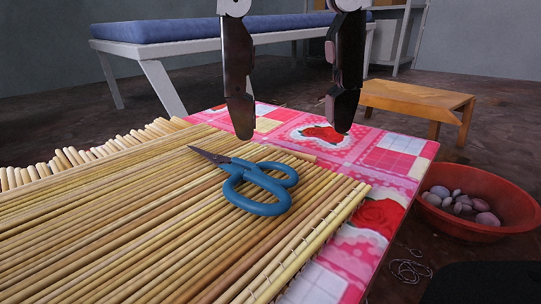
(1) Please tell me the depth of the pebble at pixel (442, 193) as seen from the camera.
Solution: Roughly 691 millimeters from the viewpoint.
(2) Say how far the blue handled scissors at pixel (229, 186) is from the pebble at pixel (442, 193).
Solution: About 690 millimeters.
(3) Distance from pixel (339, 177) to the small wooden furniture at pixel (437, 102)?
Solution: I get 791 millimeters.
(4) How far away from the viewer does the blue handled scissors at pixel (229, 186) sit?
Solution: The depth is 257 millimeters.
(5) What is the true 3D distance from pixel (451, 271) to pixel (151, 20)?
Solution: They're about 1084 millimeters apart.
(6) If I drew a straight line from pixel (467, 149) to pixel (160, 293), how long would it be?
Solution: approx 1169 millimeters
